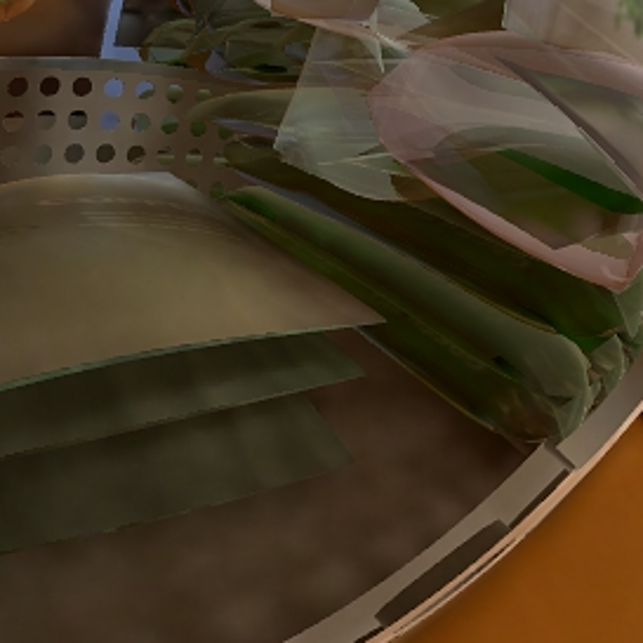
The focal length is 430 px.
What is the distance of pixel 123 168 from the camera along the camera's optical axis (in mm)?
201

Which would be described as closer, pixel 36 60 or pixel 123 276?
pixel 123 276

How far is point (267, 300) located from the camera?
0.251 feet

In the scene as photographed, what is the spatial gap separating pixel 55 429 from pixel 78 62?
0.658ft

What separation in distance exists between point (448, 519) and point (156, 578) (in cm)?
6.2

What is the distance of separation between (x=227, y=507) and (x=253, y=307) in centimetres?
3.7

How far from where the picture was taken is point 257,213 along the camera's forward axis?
19.4cm

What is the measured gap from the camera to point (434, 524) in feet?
0.269

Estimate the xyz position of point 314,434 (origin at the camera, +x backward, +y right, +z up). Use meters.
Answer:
(-0.091, -0.001, -0.025)

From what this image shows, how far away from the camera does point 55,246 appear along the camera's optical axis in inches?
2.42

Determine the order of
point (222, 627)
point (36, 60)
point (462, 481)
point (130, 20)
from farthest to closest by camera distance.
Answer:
point (130, 20), point (36, 60), point (462, 481), point (222, 627)

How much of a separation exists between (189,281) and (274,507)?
0.045 metres

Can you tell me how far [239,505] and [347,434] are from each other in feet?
0.120

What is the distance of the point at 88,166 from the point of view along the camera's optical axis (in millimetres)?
189

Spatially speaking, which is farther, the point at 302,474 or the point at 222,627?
the point at 302,474

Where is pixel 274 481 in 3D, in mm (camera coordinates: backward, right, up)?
(-75, -9, -29)

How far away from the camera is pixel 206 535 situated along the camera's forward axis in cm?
6.6

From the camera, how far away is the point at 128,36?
18.6 centimetres

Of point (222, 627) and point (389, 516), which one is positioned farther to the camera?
point (389, 516)

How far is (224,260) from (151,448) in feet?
0.122

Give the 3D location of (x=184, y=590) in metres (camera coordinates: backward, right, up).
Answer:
(-0.055, -0.022, -0.041)

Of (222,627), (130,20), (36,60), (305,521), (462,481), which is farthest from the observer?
(130,20)

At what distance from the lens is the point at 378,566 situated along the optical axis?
2.71 inches
